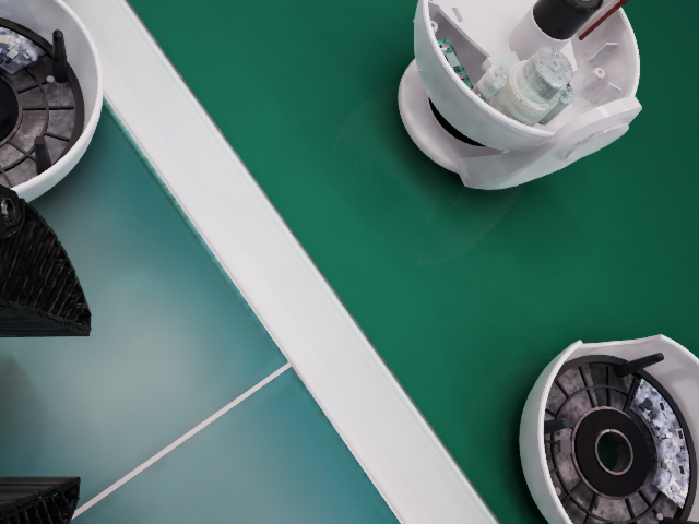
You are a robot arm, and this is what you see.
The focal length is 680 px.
how far is point (310, 16) from point (309, 98) in real life
5.6 centimetres

Which is farther away in this picture, point (67, 37) or point (309, 98)?
point (309, 98)

Going by depth from the camera, is point (310, 16) the nearer one relative to point (458, 0)?
no

